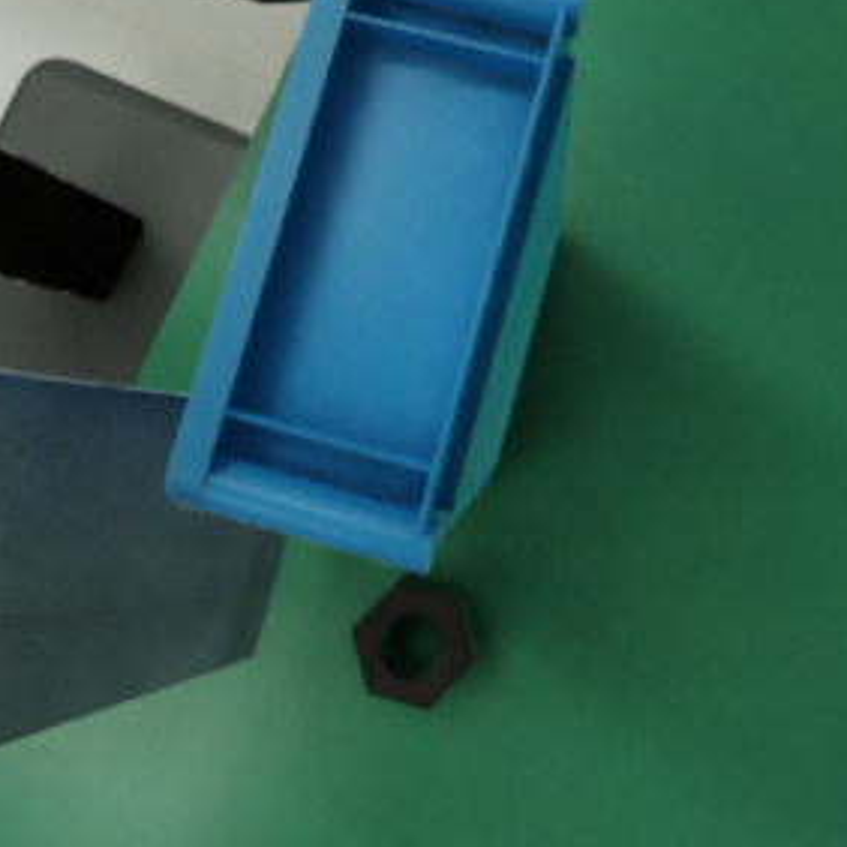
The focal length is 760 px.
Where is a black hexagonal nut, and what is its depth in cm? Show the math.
Position in the image: (403, 596)
Endpoints: (368, 693), (462, 590)
Size in pixels = sqrt((462 - 368)^2 + (693 - 590)^2) = 139 px
Actual size ≈ 10.4 cm
Depth = focal length * actual size / size in pixels = 760 * 10.4 / 139 = 56.9 cm
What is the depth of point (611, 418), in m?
0.653
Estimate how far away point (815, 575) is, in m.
0.633
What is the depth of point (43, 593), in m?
0.391
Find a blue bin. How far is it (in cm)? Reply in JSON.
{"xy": [431, 82], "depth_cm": 31.0}
